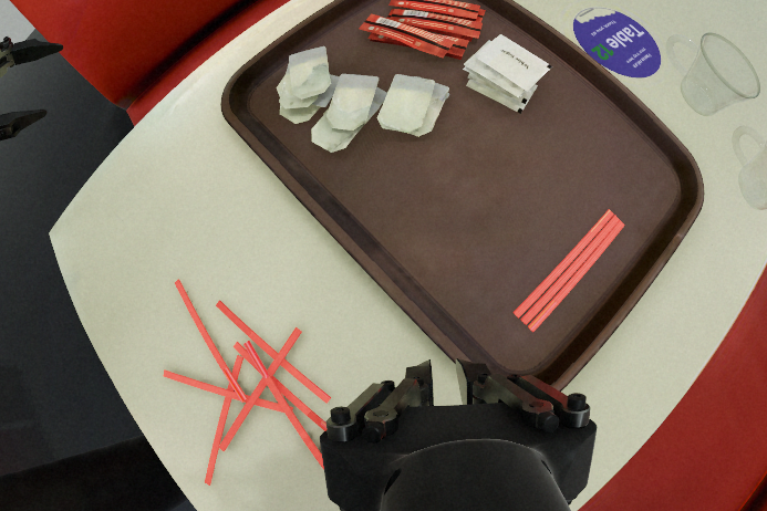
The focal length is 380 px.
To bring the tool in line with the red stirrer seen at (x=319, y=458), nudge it left.
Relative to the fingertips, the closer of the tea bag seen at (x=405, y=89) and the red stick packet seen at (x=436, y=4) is the tea bag.
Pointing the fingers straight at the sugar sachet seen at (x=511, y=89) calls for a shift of 65 mm right and 211 mm up.
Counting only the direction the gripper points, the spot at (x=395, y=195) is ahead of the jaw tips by 88 mm.
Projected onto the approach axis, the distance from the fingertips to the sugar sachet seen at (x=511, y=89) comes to 82 mm.
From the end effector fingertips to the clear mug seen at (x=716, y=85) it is 382 mm.
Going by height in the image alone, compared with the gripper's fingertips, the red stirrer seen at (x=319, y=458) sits lower.
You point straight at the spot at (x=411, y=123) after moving 22 mm left and 177 mm up.
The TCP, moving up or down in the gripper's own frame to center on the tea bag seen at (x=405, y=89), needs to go 212 mm up.
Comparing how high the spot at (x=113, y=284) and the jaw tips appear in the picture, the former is higher.
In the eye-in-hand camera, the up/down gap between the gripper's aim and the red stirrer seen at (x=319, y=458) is 96 mm down.
